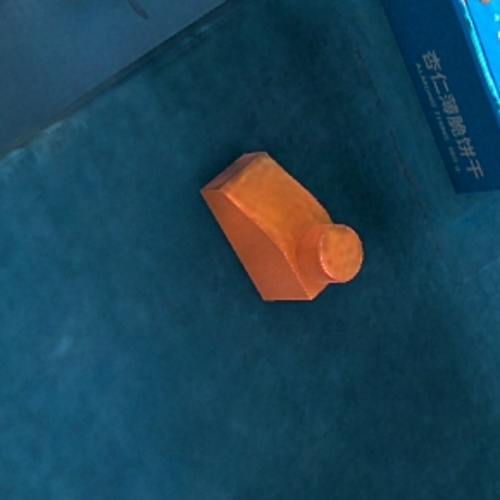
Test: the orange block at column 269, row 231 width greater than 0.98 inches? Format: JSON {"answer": true}
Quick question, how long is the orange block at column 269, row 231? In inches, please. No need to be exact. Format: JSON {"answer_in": 3}
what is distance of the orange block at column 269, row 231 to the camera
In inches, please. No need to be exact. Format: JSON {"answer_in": 29}
